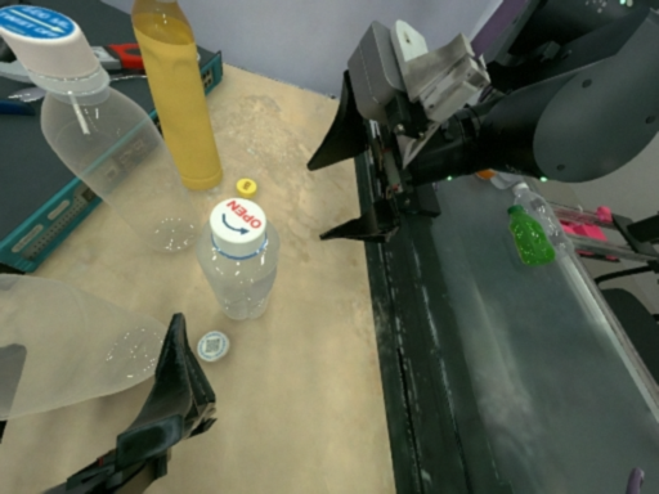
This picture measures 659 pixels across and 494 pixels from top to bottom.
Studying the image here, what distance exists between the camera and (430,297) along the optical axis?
14.32 inches

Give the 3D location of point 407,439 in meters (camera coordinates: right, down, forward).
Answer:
(0.099, 0.245, 0.276)

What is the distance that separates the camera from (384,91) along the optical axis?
11.1 centimetres

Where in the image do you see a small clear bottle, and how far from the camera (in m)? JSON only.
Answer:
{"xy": [223, 275], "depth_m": 0.136}

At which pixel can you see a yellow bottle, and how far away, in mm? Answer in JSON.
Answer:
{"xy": [179, 52], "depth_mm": 190}

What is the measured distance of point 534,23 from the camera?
14.6cm

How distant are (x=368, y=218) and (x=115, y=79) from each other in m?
0.412

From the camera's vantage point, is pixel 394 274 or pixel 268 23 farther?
pixel 268 23

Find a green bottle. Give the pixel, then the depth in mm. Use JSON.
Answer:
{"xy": [521, 232], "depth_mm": 478}

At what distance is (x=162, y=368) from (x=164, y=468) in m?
0.065

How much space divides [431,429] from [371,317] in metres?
0.152

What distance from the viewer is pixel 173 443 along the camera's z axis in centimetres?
8.7

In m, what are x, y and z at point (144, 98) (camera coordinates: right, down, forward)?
(-0.264, -0.213, 0.311)

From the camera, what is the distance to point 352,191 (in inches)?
16.67

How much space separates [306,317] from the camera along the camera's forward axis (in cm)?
29.0

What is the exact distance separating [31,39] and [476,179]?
731 millimetres

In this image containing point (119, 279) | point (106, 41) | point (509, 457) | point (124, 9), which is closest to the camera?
point (119, 279)

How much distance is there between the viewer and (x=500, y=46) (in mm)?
161

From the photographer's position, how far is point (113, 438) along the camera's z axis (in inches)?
7.56

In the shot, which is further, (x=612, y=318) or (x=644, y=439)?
(x=612, y=318)
